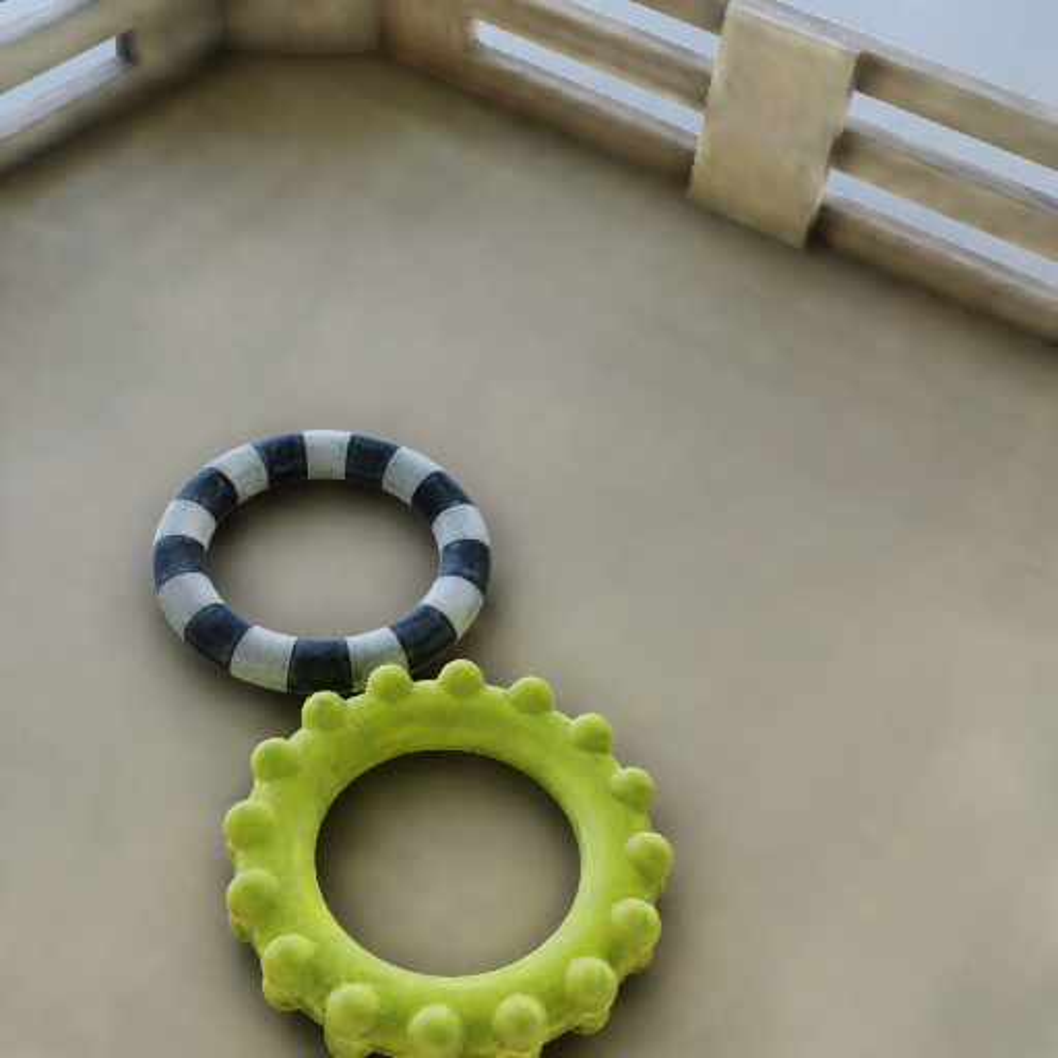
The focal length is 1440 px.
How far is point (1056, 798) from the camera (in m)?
0.245
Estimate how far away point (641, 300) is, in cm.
32.7
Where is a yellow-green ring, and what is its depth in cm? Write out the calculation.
Location: (290, 825)
Opposite edges: (229, 858), (673, 858)
Size in pixels = 673 - 229 = 444 px
Physical size: about 6.6 cm
Distance = focal length * physical size / size in pixels = 1440 * 6.6 / 444 = 21.4 cm
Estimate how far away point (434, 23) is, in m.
0.375
